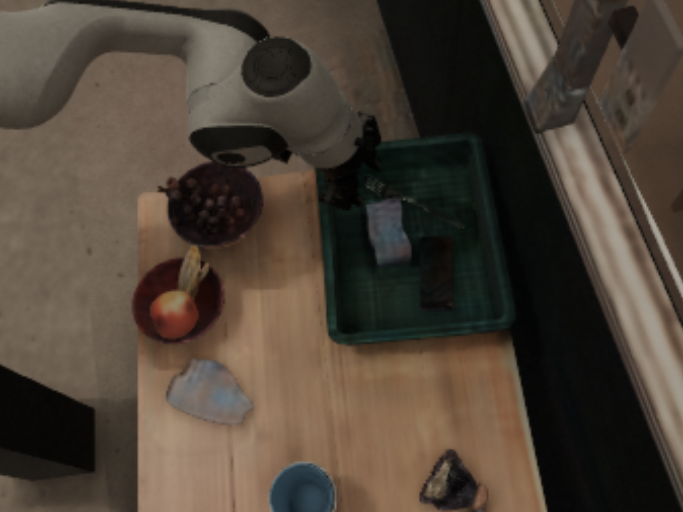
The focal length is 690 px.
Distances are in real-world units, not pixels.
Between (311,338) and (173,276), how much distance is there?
250 millimetres

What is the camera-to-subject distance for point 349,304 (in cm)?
111.5

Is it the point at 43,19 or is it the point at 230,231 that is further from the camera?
the point at 230,231

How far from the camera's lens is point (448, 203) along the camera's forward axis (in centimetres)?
117.3

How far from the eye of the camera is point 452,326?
100.8 cm

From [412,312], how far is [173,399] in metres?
0.40

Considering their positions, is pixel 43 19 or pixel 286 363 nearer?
pixel 43 19

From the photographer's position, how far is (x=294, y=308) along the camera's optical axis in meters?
1.12

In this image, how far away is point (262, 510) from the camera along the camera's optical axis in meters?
1.00

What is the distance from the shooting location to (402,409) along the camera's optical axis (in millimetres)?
1044

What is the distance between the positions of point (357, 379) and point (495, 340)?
223mm

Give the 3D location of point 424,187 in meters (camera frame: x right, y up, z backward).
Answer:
(0.142, 0.117, -1.188)

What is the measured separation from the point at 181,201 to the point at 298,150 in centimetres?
41.1

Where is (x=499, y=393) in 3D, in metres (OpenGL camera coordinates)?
(0.240, -0.209, -1.043)

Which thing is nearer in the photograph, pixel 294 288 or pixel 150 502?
pixel 150 502

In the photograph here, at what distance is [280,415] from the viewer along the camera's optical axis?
1055mm

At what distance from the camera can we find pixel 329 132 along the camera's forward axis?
0.79 metres

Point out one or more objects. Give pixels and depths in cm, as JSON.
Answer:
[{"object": "green tray", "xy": [355, 312], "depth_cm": 110.8}, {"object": "dark bowl", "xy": [252, 205], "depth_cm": 117.7}]
